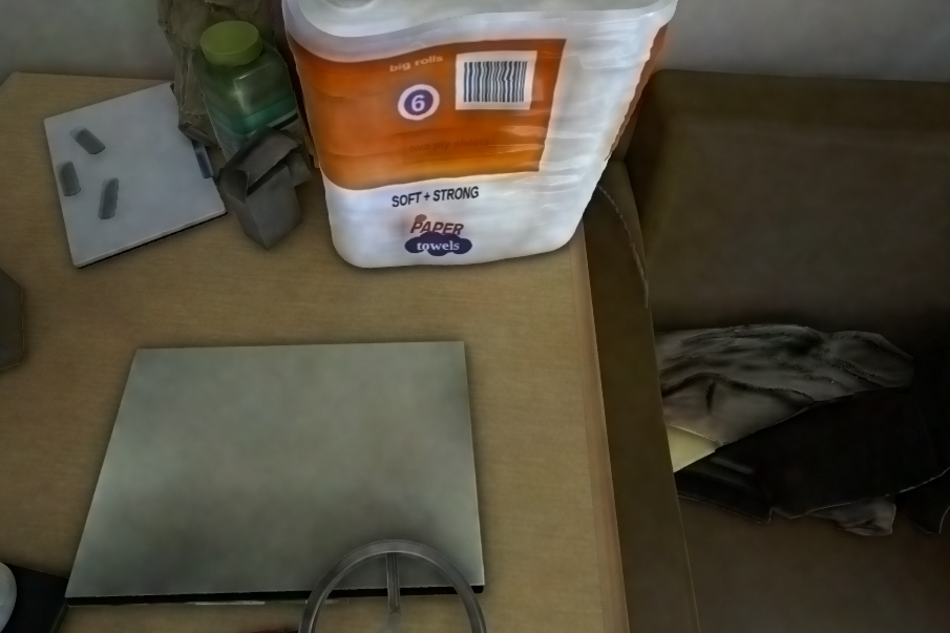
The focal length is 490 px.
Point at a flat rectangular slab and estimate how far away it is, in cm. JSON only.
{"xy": [178, 493], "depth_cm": 44.5}
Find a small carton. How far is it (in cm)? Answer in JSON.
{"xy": [277, 211], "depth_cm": 58.3}
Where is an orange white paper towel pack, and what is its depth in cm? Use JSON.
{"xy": [402, 55], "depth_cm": 37.0}
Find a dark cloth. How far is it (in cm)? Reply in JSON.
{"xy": [880, 462], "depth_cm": 67.9}
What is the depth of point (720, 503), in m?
0.715
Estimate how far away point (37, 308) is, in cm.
57.0
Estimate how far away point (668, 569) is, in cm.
49.8
